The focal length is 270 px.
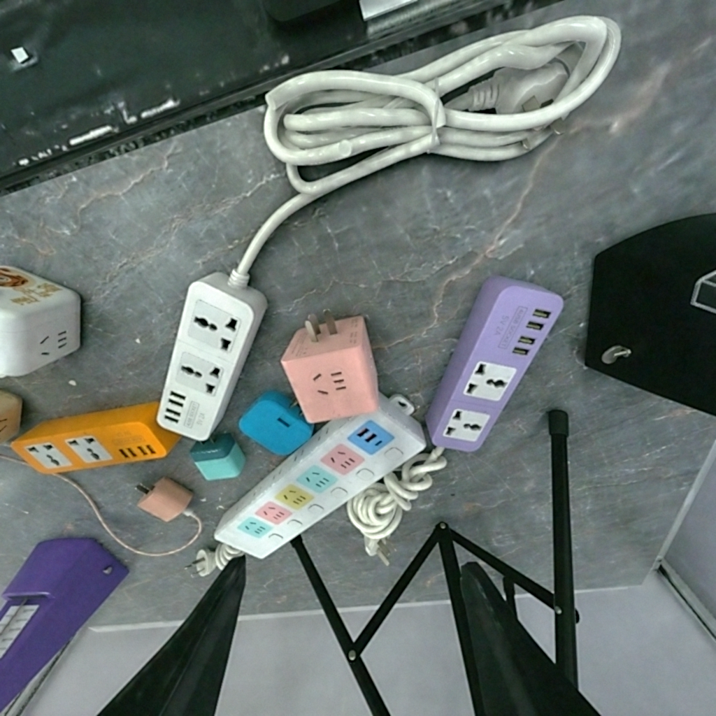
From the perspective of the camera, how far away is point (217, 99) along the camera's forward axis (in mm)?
171

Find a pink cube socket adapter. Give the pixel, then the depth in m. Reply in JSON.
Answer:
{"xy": [345, 366], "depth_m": 0.191}

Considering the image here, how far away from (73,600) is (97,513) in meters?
0.140

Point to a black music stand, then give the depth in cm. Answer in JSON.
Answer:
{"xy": [352, 654], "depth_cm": 26.1}

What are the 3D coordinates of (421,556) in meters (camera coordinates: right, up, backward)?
(0.076, -0.235, -0.324)

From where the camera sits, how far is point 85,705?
1.700ft

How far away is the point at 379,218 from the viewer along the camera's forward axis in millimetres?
199

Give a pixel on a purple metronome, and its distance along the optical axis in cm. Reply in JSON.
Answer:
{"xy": [77, 579], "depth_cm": 39.4}

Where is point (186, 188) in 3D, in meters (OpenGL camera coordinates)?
(-0.121, 0.119, -0.193)

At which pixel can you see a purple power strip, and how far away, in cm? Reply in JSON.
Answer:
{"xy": [489, 382], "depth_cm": 23.2}

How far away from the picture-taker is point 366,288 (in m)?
0.224

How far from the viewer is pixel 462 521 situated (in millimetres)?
375

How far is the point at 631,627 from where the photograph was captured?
43.2cm

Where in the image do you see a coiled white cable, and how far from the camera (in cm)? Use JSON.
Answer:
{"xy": [529, 84], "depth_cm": 14.1}

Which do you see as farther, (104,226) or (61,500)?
(61,500)

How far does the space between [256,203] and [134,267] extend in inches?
4.57

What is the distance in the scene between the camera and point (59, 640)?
1.214 ft

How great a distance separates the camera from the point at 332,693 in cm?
45.2

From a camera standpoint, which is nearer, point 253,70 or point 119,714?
point 119,714

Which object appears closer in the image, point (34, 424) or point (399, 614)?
point (34, 424)

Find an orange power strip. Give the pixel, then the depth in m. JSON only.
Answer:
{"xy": [110, 440], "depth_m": 0.272}

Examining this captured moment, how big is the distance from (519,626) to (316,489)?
0.801 ft

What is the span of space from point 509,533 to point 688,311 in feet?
1.170
